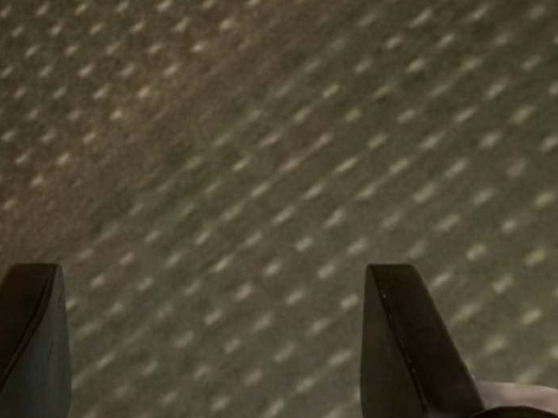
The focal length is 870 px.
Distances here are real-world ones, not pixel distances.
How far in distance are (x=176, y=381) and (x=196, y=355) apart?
2.2 cm

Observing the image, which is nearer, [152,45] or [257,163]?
[257,163]

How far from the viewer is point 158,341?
0.61 meters

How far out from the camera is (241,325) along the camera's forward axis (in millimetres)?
595

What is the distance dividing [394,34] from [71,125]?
25.7 cm

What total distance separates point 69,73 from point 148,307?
20.5cm

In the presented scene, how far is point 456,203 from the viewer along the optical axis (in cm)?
57.5

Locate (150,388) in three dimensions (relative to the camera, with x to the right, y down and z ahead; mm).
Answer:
(-88, 122, 602)

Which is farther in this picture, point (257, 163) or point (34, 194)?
point (34, 194)

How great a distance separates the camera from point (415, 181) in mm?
586

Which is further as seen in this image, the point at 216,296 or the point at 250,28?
the point at 250,28

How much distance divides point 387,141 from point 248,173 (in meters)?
0.10

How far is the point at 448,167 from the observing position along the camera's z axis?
582 millimetres

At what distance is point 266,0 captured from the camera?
2.142 ft

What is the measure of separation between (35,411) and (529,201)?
0.50m

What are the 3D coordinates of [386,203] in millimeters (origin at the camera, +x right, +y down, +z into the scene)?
(71, -4, 588)

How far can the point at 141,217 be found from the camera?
25.06 inches

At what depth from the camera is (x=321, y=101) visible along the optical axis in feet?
2.03

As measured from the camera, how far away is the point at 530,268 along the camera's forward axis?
1.811 feet

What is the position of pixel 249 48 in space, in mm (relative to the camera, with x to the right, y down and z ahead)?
(-22, -120, 646)

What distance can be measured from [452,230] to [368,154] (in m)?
0.08
